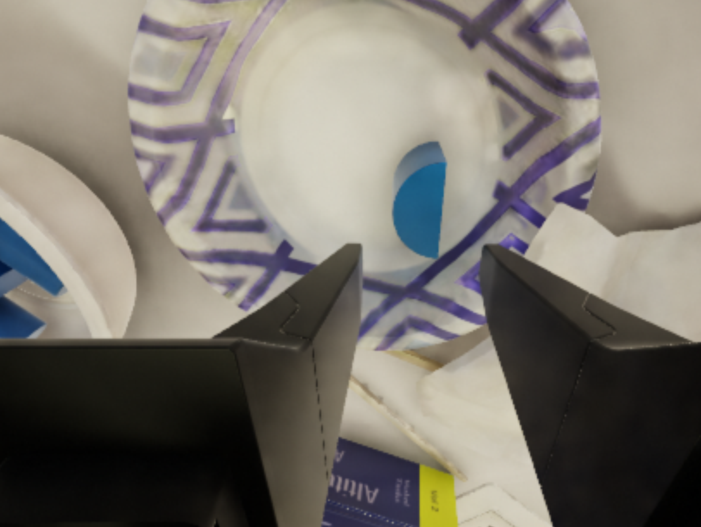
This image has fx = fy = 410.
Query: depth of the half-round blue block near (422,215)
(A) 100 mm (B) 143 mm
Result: B
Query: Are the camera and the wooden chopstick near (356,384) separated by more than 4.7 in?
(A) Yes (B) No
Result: A
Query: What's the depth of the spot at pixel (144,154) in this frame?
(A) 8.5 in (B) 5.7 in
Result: B
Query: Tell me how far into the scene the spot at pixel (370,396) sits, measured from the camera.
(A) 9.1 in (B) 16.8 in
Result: A
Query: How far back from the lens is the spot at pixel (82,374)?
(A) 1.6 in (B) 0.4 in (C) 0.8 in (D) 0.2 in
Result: A
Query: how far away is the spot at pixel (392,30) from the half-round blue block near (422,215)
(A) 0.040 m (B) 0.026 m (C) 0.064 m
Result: C
